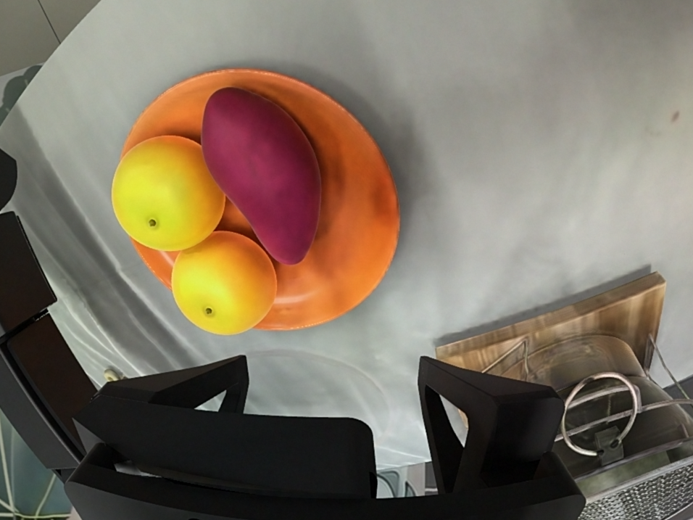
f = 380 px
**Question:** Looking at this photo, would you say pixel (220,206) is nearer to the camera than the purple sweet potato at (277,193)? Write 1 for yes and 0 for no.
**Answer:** 0

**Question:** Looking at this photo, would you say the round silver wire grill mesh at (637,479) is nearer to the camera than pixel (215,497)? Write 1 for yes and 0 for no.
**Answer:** 0

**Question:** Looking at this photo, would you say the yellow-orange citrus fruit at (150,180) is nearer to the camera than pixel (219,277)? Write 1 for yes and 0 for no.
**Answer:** 1

